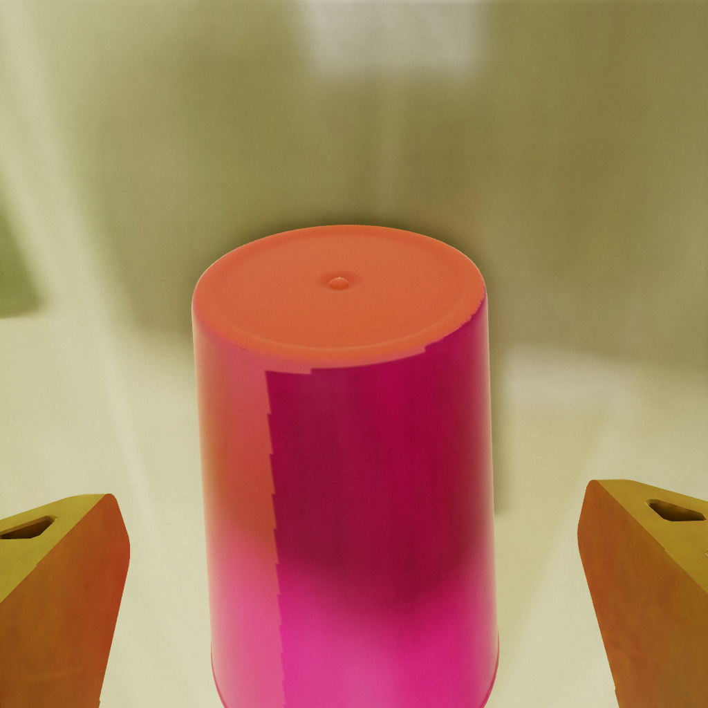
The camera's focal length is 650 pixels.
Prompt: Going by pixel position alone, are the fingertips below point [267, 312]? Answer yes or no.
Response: Yes.

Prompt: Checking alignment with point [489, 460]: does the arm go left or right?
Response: right

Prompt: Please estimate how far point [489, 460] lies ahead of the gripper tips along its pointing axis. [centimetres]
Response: 0.7

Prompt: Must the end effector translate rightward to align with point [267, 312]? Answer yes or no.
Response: No.

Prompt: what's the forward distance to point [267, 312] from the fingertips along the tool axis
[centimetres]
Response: 0.8

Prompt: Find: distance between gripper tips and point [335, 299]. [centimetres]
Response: 3.2

